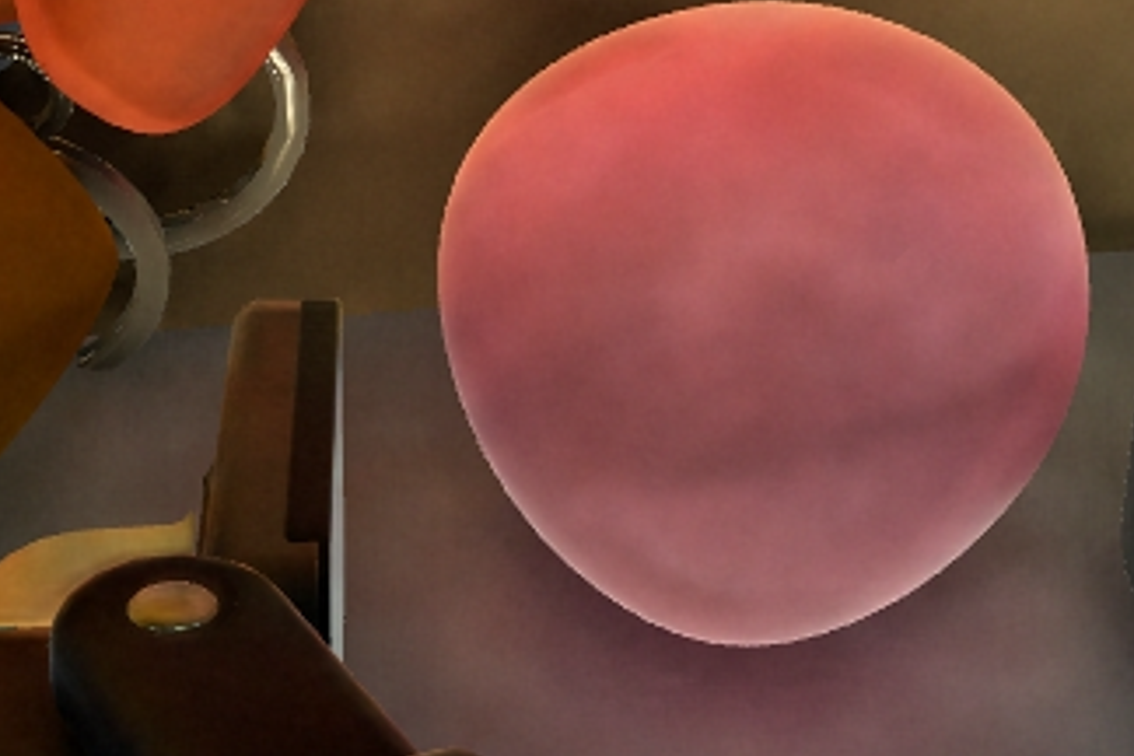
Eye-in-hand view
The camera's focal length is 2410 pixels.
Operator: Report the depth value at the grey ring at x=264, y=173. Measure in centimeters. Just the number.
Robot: 18.0
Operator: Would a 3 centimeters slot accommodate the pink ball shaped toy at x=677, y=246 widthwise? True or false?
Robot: false
